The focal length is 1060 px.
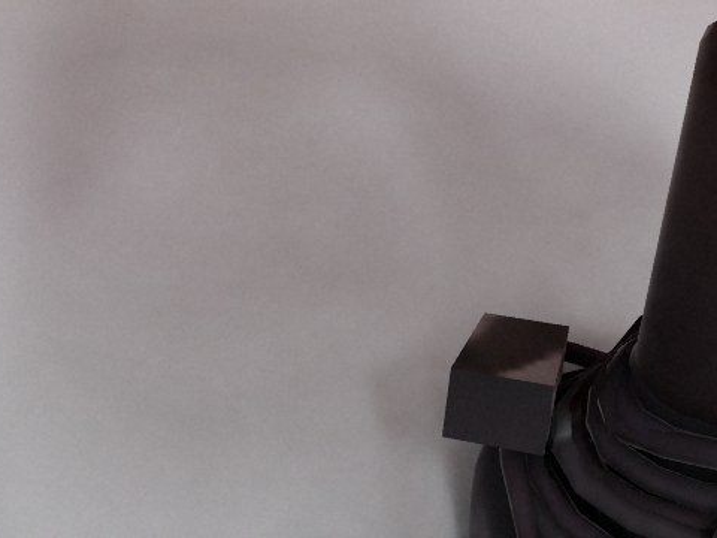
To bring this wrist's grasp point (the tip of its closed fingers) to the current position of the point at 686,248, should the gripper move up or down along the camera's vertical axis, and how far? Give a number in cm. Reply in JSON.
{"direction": "up", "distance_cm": 2.4}

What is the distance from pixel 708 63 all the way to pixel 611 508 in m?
0.10

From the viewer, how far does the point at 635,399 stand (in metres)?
0.23

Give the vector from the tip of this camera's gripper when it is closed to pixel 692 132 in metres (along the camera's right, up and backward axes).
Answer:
(0.052, 0.045, -0.060)

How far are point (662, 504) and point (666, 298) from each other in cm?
4.6

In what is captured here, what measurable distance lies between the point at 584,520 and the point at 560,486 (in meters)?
0.01

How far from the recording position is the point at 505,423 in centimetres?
24.3

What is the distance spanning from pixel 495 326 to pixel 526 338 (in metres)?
0.01

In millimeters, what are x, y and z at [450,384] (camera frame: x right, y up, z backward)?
(21, -27, -245)

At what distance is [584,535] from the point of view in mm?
232

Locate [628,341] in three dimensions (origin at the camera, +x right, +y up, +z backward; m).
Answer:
(0.065, -0.018, -0.254)

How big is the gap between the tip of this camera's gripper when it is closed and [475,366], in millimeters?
119

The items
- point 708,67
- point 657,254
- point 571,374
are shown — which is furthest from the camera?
point 571,374

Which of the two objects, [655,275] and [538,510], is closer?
[655,275]

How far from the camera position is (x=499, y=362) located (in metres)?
0.25

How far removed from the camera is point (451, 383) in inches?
9.64

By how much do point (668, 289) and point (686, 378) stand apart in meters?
0.02

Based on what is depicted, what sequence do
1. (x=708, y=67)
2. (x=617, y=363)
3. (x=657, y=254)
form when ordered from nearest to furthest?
1. (x=708, y=67)
2. (x=657, y=254)
3. (x=617, y=363)

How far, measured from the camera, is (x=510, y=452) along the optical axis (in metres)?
0.25

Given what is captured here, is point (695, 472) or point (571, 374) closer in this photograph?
point (695, 472)

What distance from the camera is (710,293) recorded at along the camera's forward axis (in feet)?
0.66

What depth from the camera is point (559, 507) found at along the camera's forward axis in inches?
9.35

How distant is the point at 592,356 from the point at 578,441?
0.209ft

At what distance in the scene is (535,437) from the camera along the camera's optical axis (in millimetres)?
242

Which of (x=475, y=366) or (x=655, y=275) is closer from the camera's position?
(x=655, y=275)

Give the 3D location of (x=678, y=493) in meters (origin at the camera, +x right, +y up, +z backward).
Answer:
(0.067, -0.047, -0.220)
